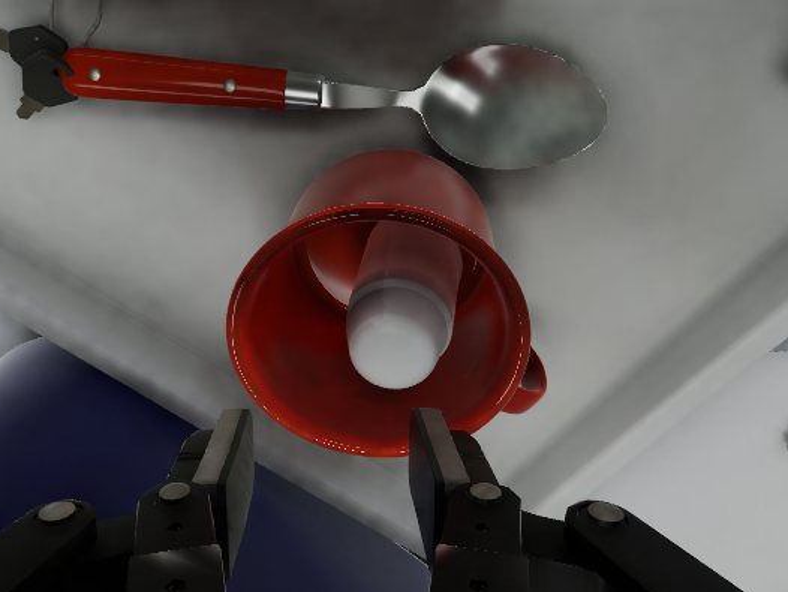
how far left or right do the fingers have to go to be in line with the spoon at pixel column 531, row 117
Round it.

Right: 0.07 m.

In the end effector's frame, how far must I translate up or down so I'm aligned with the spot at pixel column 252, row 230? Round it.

Up: 0.04 m.

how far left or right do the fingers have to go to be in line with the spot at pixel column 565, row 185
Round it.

Right: 0.09 m.

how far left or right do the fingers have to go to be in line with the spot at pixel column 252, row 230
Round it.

Left: 0.03 m.

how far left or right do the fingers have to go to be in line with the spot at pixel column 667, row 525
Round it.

Right: 0.17 m.

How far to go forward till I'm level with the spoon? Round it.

0.09 m.

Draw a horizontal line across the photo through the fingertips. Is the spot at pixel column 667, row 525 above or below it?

Below.

